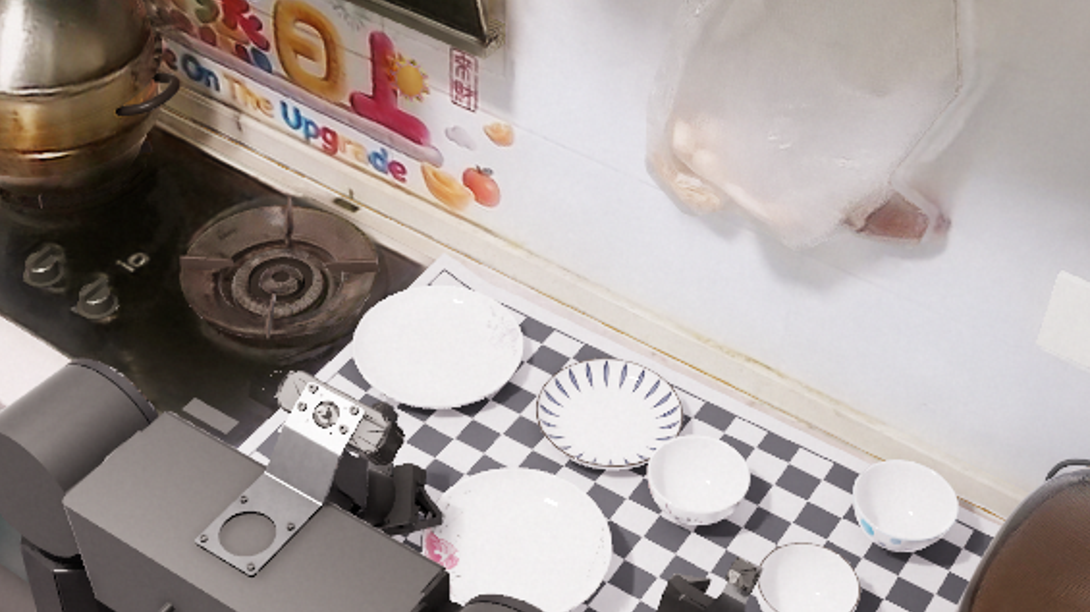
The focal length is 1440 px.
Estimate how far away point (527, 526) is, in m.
1.627
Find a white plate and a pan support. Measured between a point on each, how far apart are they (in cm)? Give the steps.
White plate: pixel (406, 334), depth ≈ 186.2 cm
Pan support: pixel (348, 290), depth ≈ 187.0 cm
Difference across the image ≈ 9.5 cm
Depth difference = 187.0 - 186.2 = 0.8 cm
Straight-line distance = √(difference across the image² + depth difference²) = √(9.5² + 0.8²) = 9.5 cm
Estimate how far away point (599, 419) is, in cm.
177.1
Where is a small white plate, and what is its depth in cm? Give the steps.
Location: (573, 417)
Opposite edges: (536, 414), (682, 414)
Size in the image = 682 - 536 = 146 px
Real size ≈ 17.8 cm
Depth = focal length × real size / size in the image = 1440 × 17.8 / 146 = 175.6 cm
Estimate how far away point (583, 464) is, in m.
1.703
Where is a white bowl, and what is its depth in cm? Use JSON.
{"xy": [788, 593], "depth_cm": 160.3}
